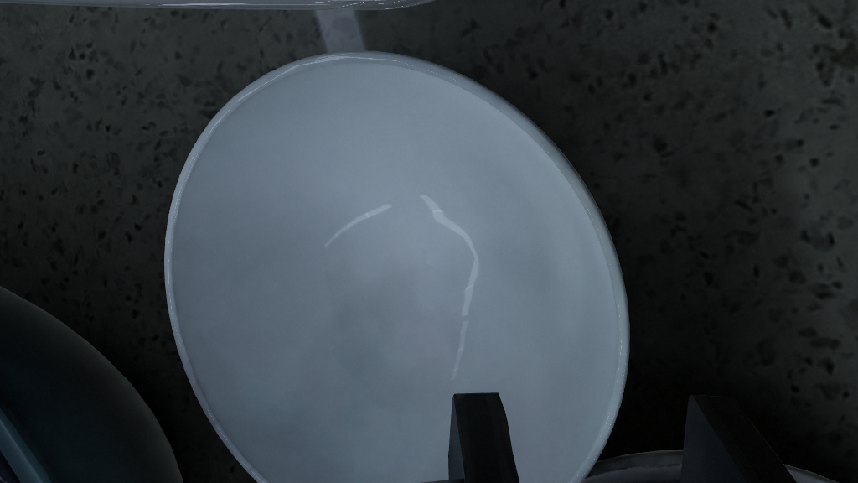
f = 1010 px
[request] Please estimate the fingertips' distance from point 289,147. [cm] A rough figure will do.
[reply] Close to 15 centimetres.
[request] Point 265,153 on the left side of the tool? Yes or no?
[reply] yes
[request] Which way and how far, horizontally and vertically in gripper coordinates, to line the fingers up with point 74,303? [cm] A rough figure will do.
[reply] Go 15 centimetres to the left and 4 centimetres down.
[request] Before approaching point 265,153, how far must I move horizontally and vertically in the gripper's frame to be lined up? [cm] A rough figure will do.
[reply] The alignment correction needed for point 265,153 in the gripper's frame is 7 centimetres to the left and 3 centimetres up.
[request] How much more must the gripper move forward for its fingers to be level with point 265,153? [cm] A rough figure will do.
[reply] Point 265,153: 13 centimetres.
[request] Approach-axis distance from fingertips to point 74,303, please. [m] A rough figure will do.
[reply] 0.20 metres ahead.
